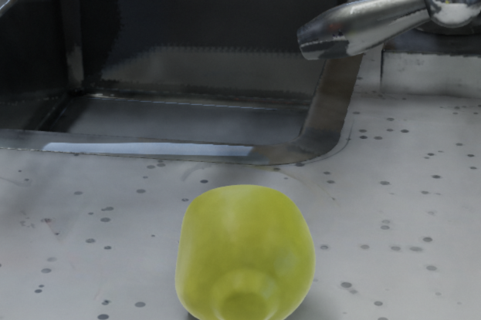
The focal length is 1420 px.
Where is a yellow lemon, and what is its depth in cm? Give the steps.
Position in the image: (266, 268)
Edge pixels: (178, 249), (314, 267)
Span in pixels = √((314 - 178)² + (267 - 249)²) = 137 px
Real span ≈ 3.9 cm
Depth = focal length × real span / span in pixels = 1420 × 3.9 / 137 = 40.4 cm
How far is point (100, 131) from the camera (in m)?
0.714
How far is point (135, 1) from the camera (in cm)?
74.1
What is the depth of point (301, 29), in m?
0.565
